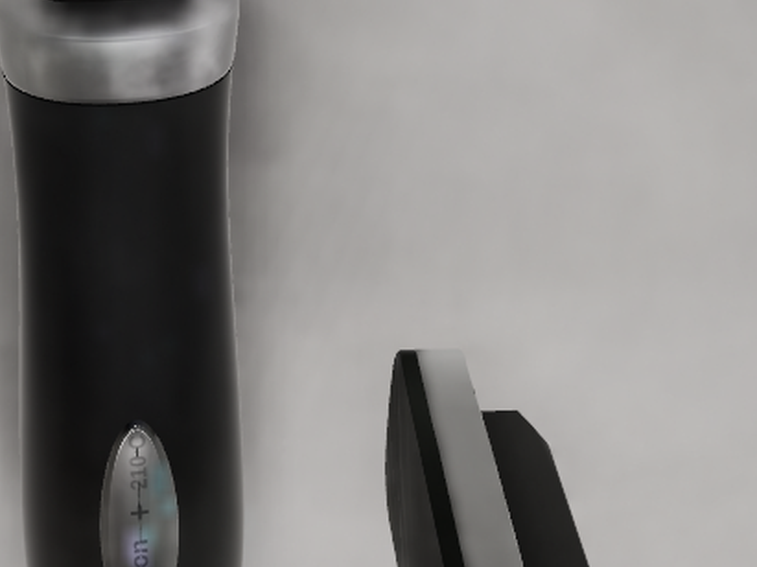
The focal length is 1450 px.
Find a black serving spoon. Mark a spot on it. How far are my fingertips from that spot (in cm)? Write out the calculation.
Where the fingertips would meet: pixel (129, 384), depth: about 15.5 cm
Black serving spoon: pixel (150, 527), depth: about 17.5 cm
Ahead = object depth - fingertip depth = 17.5 - 15.5 = 2.0 cm
Right of the fingertips: about 0.2 cm
Down from the fingertips: about 2.1 cm
Total distance = sqrt(ahead^2 + right^2 + down^2) = sqrt(2.0^2 + 0.2^2 + 2.1^2) = 2.9 cm
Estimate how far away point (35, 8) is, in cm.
14.3
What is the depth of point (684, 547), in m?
0.214
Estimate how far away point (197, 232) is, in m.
0.157
